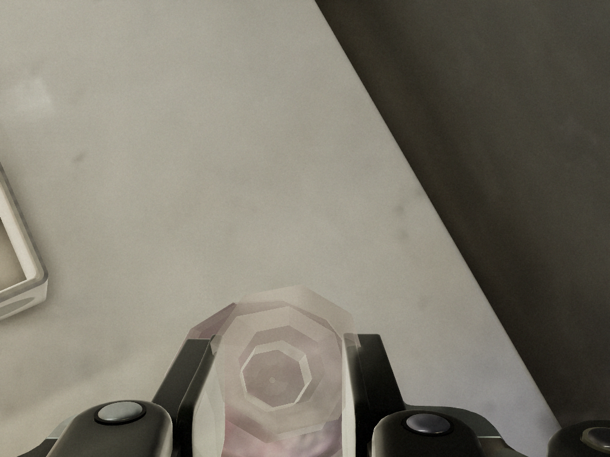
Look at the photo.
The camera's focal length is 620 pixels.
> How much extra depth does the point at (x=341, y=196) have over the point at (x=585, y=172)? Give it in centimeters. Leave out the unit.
4.4
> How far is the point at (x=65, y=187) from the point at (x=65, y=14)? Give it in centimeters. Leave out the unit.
7.1
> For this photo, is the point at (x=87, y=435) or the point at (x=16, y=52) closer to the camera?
point at (x=87, y=435)
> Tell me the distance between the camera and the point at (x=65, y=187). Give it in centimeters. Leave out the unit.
21.5
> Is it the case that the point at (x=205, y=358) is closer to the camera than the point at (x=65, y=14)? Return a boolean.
True
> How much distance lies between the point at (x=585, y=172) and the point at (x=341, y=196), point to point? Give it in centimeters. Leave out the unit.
8.4
